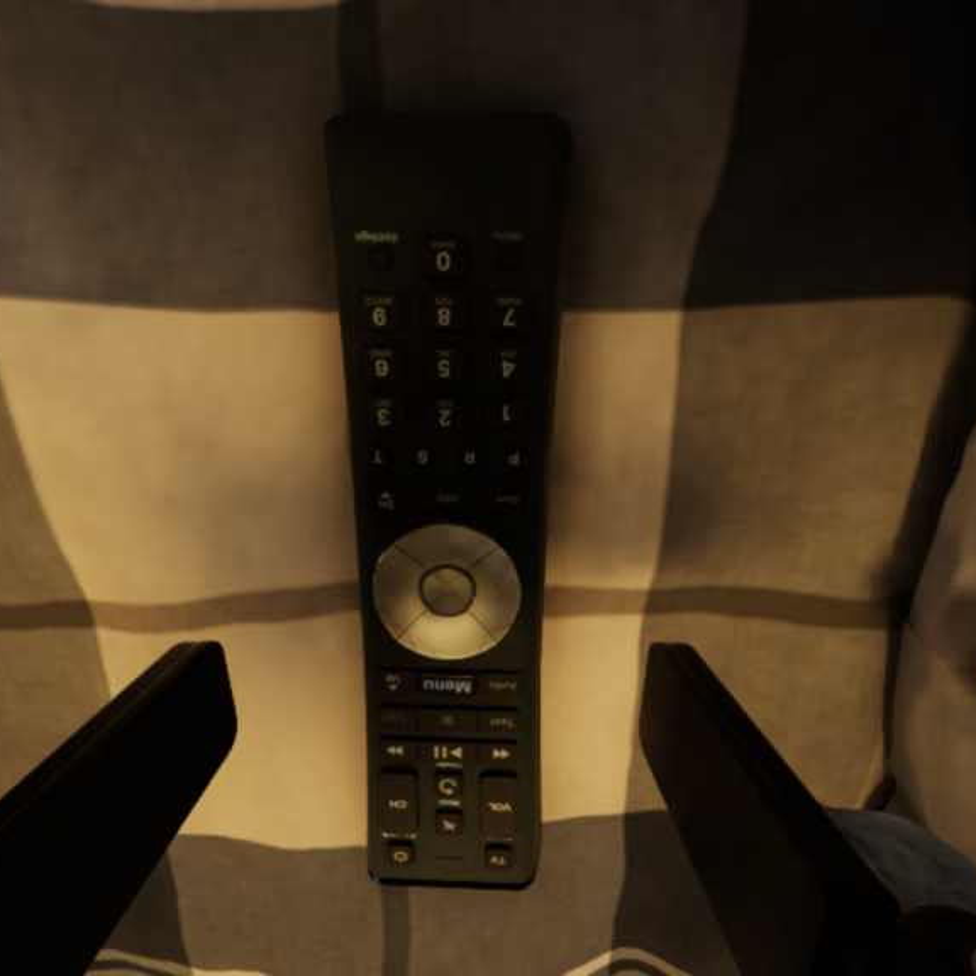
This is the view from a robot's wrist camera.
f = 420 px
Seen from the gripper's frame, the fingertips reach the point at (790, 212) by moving 3.1 inches to the right, 3.4 inches up and 1.5 inches forward.
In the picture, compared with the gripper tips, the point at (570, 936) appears lower.
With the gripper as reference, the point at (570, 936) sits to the right.
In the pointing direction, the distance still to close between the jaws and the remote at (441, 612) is 0.7 inches.
